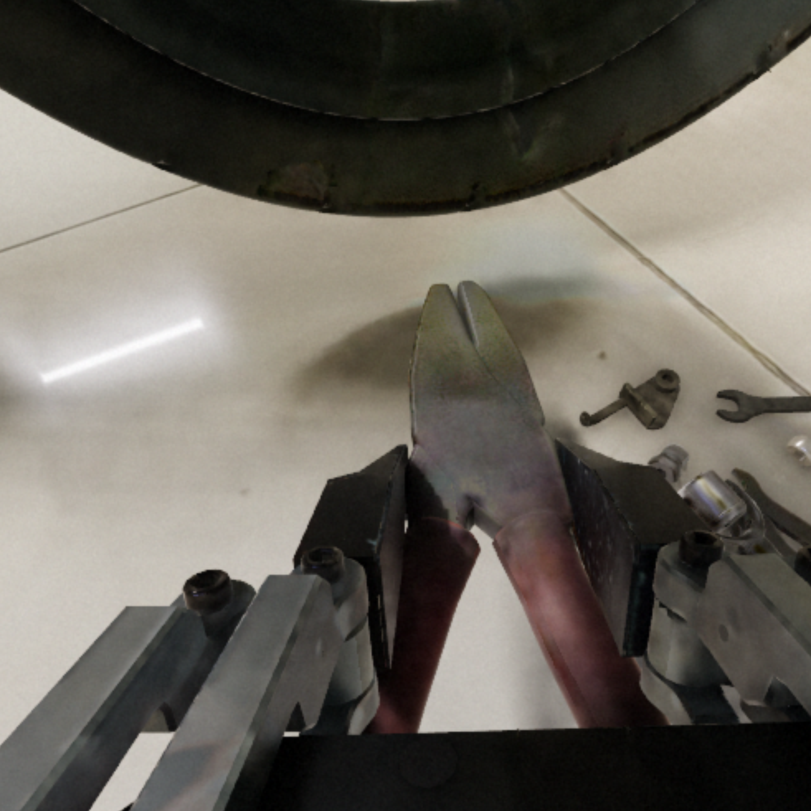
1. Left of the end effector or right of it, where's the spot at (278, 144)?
Left
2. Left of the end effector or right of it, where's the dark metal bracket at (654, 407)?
Right
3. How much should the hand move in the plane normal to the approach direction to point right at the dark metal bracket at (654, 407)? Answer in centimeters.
10.1 centimeters to the right, 3.7 centimeters down
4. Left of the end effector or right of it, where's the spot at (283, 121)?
Left
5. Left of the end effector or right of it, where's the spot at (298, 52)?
Left
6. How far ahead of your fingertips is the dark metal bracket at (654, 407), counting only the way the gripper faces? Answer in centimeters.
Approximately 14.9 centimeters
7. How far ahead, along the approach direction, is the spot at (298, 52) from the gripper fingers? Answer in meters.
Approximately 0.156 meters
